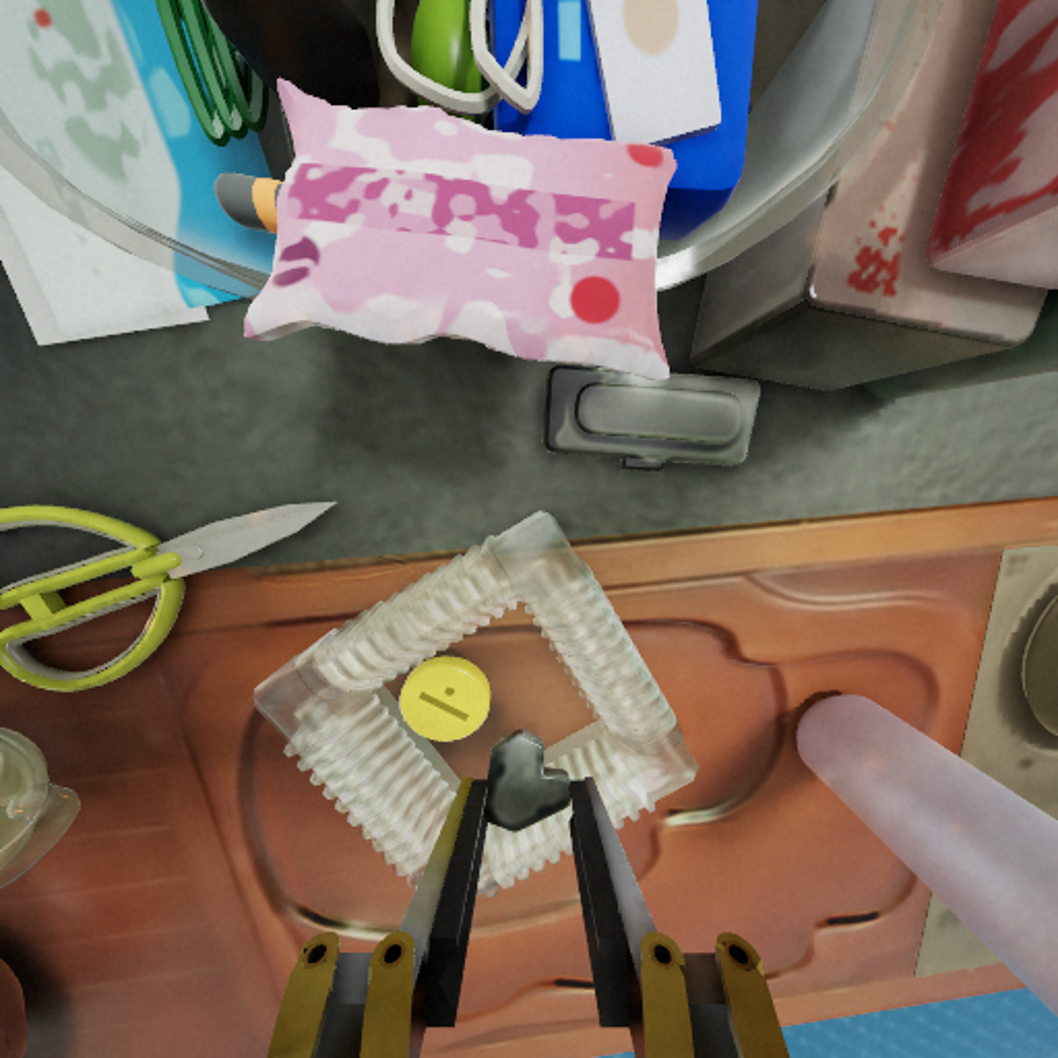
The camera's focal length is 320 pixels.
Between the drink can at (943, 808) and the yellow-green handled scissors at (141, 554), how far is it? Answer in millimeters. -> 387 millimeters
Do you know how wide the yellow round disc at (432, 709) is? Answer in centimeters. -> 4.6 centimeters
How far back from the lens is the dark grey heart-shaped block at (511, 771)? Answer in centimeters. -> 15.0 centimeters
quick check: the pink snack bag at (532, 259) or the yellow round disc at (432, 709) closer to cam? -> the pink snack bag
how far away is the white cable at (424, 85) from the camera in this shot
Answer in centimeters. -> 7.4 centimeters
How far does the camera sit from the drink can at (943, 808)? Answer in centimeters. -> 14.3 centimeters
